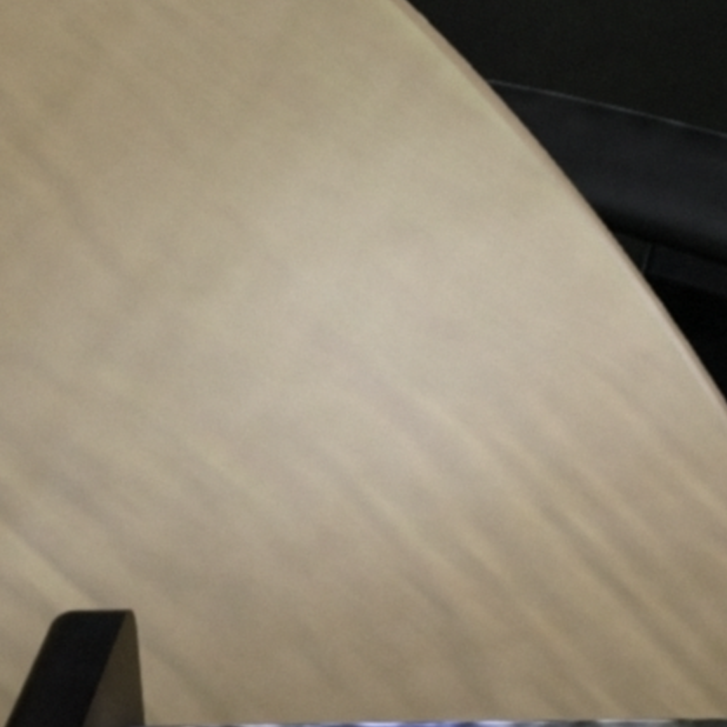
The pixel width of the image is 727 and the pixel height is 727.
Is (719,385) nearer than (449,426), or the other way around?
(449,426)

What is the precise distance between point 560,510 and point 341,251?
6.8 cm

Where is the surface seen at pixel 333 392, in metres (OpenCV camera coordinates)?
(-0.006, 0.006, 0.253)

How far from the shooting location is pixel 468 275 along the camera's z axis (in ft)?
0.845

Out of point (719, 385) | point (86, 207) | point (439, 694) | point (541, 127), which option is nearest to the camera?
point (439, 694)

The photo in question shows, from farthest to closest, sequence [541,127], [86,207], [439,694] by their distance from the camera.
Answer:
[541,127], [86,207], [439,694]

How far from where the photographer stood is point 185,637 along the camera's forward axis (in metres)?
0.242

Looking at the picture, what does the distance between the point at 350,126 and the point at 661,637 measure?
0.120 m

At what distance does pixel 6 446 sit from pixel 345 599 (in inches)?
2.89

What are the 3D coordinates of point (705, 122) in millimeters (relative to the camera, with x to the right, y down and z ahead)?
(282, -199, 1043)

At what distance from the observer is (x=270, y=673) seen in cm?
23.9

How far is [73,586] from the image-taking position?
24.6 centimetres

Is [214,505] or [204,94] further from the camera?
[204,94]

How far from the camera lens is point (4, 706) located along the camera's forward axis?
24.0 centimetres

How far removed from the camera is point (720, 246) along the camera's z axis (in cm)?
35.8

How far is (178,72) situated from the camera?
10.77 inches

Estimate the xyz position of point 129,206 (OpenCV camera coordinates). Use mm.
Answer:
(-48, -33, 266)

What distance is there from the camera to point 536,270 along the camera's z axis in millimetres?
257

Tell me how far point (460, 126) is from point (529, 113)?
0.125 m

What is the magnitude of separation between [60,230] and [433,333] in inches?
3.16

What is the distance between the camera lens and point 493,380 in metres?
0.251

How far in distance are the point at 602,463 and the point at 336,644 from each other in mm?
61
